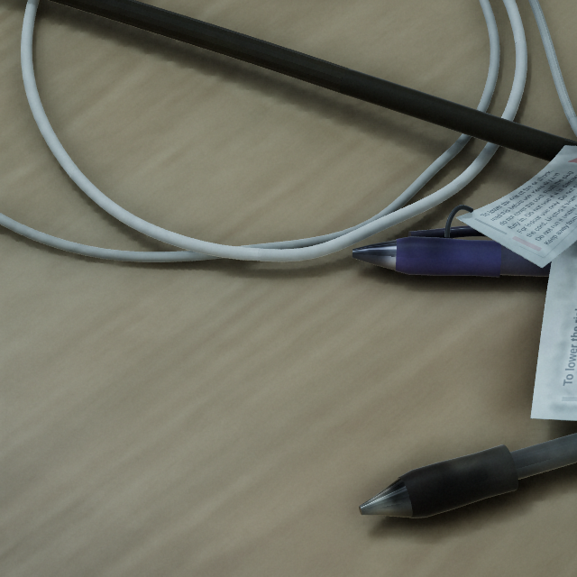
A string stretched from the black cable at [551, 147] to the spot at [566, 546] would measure five inches.
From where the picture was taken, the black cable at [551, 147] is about twenty-eight inches away.
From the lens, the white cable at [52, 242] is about twenty-eight inches away.
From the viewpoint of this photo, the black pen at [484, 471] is twenty-five inches away.
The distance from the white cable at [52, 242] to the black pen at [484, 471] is six inches.
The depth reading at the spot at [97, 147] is twenty-nine inches.
